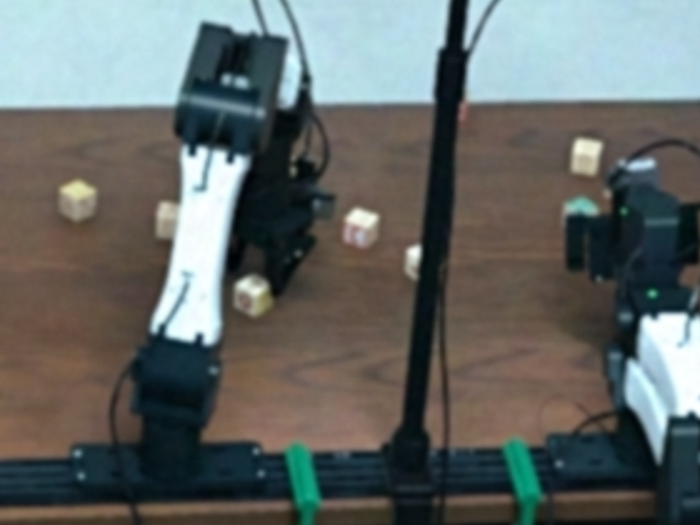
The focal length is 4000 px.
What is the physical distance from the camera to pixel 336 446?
4.22 metres

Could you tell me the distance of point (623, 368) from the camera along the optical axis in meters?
4.14

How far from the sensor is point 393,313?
4.45 meters

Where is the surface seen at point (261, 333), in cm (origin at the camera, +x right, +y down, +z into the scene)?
(-9.7, 7.8, 439.3)

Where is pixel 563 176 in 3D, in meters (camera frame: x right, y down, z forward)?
(0.252, -0.102, 4.724)

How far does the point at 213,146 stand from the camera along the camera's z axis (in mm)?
4018

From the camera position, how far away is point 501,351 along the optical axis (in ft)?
14.44

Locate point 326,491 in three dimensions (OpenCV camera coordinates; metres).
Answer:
(-0.025, 0.237, 4.139)

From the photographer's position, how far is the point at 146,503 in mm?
4110

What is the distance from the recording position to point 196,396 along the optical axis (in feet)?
13.32

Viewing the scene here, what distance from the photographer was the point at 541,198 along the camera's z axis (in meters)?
4.68

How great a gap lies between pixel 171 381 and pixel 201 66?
0.32 metres

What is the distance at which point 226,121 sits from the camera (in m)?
4.02
